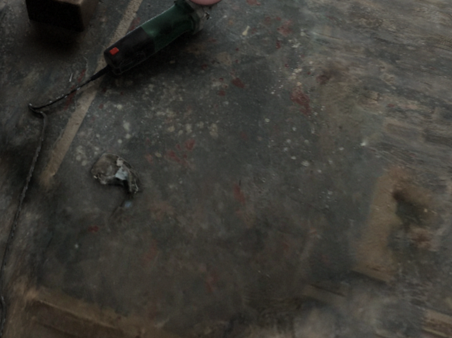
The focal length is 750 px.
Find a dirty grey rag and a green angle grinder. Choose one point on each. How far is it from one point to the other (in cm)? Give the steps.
Dirty grey rag: pixel (117, 172), depth: about 159.4 cm
Green angle grinder: pixel (153, 39), depth: about 168.7 cm
Difference in the image plane: about 30.7 cm
Depth difference = 168.7 - 159.4 = 9.3 cm
Distance = sqrt(difference in the image plane^2 + depth difference^2) = sqrt(30.7^2 + 9.3^2) = 32.1 cm
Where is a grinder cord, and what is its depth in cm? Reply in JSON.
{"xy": [23, 193], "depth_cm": 156.7}
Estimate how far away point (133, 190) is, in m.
1.58
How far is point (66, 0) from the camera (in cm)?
169.2
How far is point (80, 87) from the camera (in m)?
1.68
